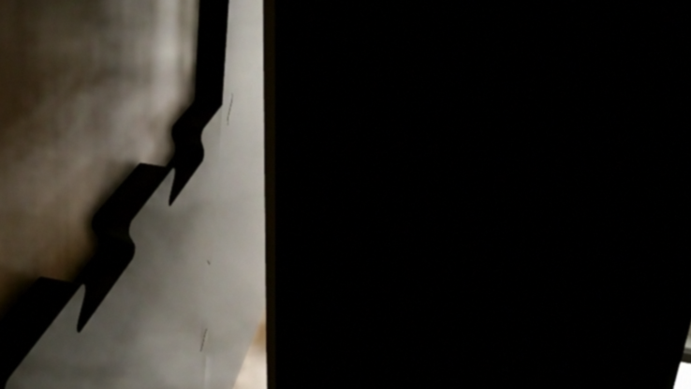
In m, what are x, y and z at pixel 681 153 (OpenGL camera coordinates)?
(0.012, 0.001, -0.035)

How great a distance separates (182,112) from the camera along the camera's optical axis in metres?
0.513

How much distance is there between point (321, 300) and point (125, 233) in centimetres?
36.3

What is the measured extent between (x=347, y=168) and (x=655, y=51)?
0.011 m

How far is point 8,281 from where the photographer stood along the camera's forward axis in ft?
1.016

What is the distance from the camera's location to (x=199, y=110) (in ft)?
1.711

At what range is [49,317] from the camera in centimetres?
31.2

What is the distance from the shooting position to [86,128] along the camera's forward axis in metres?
0.365

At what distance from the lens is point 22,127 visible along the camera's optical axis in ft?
0.994

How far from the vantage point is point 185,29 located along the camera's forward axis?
494mm

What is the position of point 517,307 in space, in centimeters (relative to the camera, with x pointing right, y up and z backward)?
(0.7, -0.5, -3.7)

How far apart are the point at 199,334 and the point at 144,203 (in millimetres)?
189

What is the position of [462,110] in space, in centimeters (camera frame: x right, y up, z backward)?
(0.4, 0.3, -3.3)

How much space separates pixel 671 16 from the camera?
0.032 m

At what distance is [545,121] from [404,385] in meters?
0.013

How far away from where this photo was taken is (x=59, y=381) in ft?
1.067
